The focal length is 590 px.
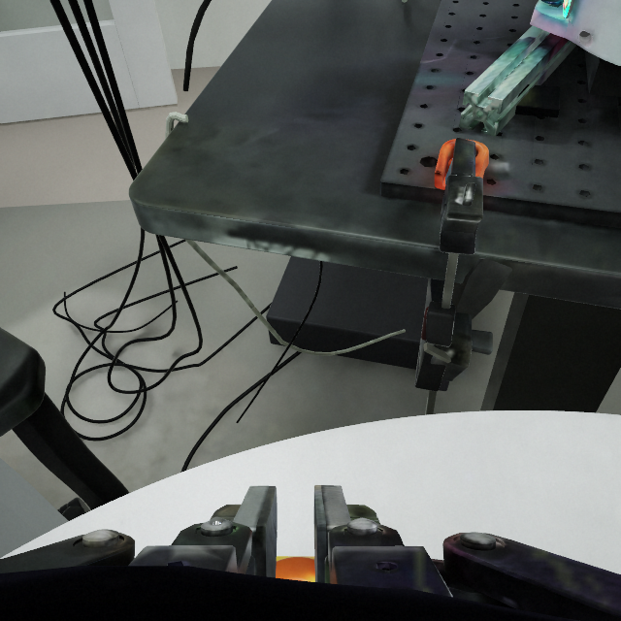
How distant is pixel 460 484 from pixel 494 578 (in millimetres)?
216

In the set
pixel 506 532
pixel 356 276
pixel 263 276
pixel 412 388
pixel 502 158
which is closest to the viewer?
pixel 506 532

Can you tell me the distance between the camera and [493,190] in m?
0.33

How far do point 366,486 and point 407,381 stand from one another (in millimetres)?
948

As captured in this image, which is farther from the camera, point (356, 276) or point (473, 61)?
point (356, 276)

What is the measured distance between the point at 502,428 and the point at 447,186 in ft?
0.42

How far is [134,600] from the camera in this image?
0.02m

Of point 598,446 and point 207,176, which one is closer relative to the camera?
point 598,446

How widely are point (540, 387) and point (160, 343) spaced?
99.6 cm

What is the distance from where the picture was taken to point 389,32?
502 millimetres

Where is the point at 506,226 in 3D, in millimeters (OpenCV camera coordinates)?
(110, -47, 328)

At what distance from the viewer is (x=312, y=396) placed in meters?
1.21

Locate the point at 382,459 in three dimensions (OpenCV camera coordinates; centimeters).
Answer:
(3.7, 7.6, 30.1)

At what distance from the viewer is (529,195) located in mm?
329

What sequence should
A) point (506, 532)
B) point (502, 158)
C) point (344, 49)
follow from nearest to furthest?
point (506, 532) → point (502, 158) → point (344, 49)

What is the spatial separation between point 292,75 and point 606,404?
1.00 metres

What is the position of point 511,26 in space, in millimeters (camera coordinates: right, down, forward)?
(162, -228, 471)

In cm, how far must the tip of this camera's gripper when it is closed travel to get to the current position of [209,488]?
16.3

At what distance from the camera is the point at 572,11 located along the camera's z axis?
0.37m

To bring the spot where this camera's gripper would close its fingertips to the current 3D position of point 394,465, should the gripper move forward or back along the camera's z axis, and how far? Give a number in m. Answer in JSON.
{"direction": "forward", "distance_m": 0.155}

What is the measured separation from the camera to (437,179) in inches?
13.10

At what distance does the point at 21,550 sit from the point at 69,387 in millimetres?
1020

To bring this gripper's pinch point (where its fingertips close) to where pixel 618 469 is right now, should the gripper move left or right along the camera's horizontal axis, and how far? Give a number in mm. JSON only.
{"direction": "right", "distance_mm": 156}

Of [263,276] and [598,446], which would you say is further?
[263,276]

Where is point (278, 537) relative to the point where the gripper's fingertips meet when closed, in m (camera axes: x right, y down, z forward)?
(-0.011, 0.054, 0.134)

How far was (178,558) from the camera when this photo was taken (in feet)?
0.24

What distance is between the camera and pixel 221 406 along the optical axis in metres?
1.21
